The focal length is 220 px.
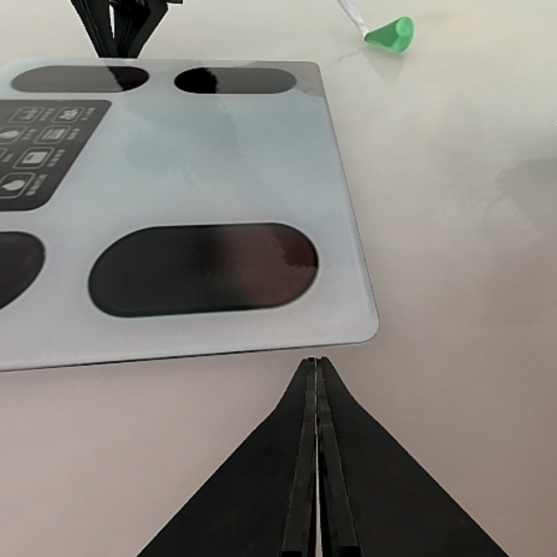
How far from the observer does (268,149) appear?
14.4 centimetres

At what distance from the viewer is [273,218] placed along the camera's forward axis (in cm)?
11.7

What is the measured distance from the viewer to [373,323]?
8.6 cm

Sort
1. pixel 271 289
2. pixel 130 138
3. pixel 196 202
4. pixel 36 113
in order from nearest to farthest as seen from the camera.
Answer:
pixel 271 289, pixel 196 202, pixel 130 138, pixel 36 113

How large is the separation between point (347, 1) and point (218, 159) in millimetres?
322

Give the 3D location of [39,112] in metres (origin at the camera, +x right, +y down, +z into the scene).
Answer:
(-0.157, -0.115, 0.181)

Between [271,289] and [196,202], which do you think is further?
[196,202]

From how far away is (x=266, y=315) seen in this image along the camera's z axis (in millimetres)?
93

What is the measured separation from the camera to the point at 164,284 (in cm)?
10.5

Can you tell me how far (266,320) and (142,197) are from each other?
0.10m

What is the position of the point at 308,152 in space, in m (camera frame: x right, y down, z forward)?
(0.023, -0.082, 0.141)

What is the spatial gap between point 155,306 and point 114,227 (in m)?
0.05

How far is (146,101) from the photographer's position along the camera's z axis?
0.594 feet

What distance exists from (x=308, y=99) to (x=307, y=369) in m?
0.20

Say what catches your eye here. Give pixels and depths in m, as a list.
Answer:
- green handled scraper [389, 36]: 0.234 m
- bathroom scale [156, 159]: 0.147 m

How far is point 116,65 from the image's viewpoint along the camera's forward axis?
0.21m

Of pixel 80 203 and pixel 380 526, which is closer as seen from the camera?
pixel 380 526

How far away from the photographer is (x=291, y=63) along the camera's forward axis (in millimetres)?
203
